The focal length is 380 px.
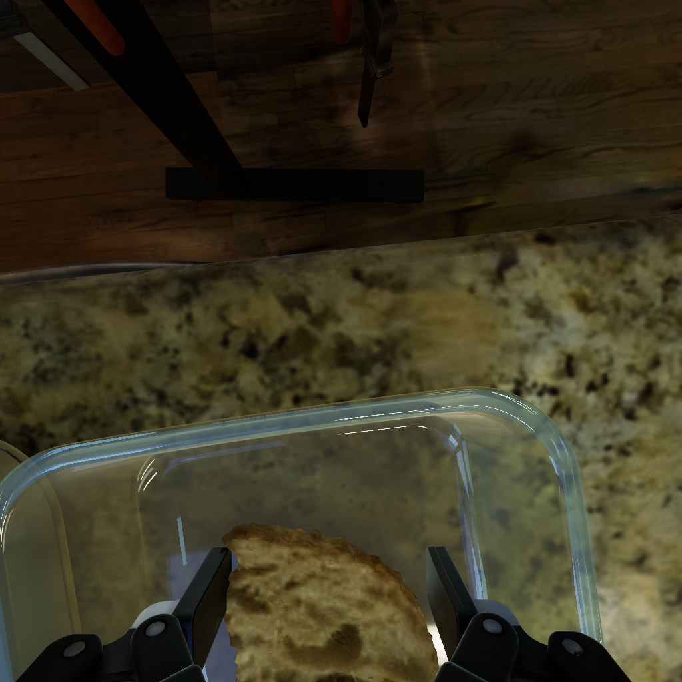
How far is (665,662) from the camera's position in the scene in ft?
0.531

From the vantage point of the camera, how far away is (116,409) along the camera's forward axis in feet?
0.520

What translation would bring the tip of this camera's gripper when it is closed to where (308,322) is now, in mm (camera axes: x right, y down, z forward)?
(-9, -97, 1)

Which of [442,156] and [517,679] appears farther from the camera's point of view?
[442,156]

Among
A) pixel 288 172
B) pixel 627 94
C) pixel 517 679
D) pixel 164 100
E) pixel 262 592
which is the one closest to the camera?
pixel 517 679

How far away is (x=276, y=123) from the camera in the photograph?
105.0 centimetres

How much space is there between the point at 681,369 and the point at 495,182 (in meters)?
1.045

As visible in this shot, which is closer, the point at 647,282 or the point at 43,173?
the point at 647,282

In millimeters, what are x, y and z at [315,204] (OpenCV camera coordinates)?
(-72, -381, 1057)

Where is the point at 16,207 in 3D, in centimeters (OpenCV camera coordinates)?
(-90.9, -37.4, 105.9)

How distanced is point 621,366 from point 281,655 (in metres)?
0.177

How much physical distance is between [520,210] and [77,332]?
114.6 centimetres

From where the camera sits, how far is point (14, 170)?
1.055m

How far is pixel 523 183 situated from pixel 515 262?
1.079 m

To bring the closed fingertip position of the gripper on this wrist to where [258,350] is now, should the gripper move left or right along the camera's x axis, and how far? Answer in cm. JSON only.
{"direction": "left", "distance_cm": 3.0}

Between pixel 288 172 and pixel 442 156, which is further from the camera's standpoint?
pixel 442 156

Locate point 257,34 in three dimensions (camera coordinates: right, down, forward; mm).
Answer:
(-230, -843, 1042)

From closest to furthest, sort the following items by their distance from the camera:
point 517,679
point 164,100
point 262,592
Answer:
point 517,679, point 262,592, point 164,100

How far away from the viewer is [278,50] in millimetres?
1043

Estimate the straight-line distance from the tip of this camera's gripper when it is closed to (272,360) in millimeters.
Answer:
84

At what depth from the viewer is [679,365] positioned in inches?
6.21

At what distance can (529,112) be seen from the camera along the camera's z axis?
1.048 meters

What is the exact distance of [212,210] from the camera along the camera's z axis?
1058mm

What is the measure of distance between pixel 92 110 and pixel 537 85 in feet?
4.051

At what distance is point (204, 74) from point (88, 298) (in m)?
1.176

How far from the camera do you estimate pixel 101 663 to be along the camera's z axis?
0.098 metres

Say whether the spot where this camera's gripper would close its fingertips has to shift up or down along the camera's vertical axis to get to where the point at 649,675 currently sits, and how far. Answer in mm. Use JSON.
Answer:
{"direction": "down", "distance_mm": 55}
